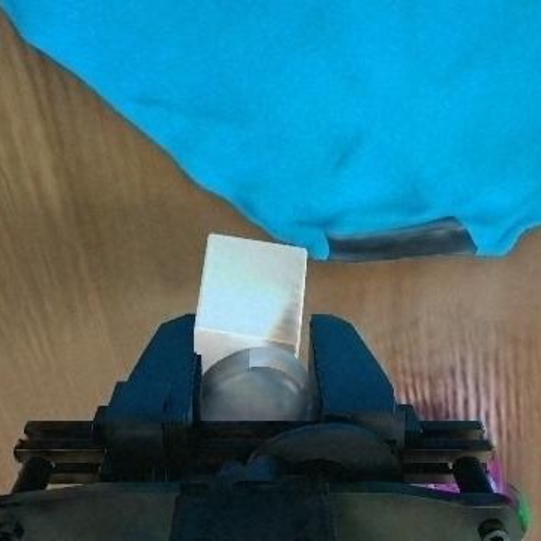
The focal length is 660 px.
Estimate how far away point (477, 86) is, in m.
0.215
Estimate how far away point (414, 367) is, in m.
0.266
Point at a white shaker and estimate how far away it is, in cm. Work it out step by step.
Position in the image: (253, 274)
Edges: (198, 302), (301, 311)
Size in pixels = sqrt((301 - 198)^2 + (311 - 302)^2) = 103 px
True size: about 2.7 cm
Distance = focal length * true size / size in pixels = 660 * 2.7 / 103 = 17.3 cm
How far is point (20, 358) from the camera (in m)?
0.261
